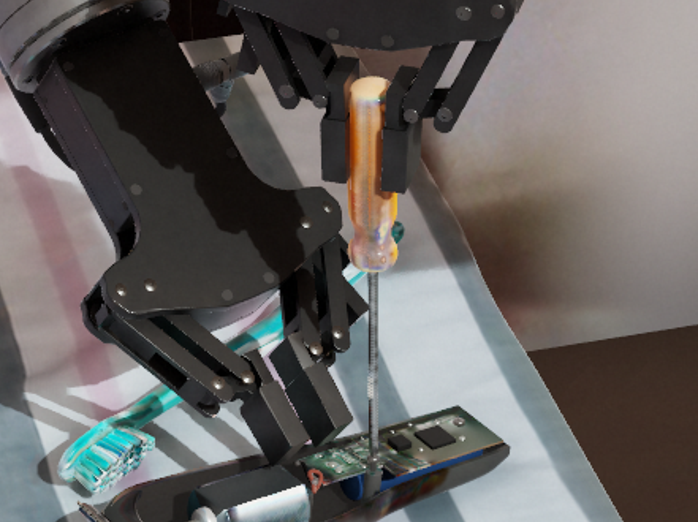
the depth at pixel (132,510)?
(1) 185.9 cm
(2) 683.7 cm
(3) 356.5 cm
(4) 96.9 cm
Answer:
(4) 96.9 cm
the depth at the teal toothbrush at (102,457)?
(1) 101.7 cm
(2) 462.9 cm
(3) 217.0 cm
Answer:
(1) 101.7 cm
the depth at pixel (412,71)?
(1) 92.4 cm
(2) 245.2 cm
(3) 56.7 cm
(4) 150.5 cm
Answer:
(1) 92.4 cm
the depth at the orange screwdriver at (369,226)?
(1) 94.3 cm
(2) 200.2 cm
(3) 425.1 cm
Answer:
(1) 94.3 cm
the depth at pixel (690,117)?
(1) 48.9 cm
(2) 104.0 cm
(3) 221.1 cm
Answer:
(3) 221.1 cm
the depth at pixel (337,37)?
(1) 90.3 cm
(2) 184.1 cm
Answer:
(1) 90.3 cm
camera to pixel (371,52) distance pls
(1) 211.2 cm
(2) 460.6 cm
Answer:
(1) 211.2 cm
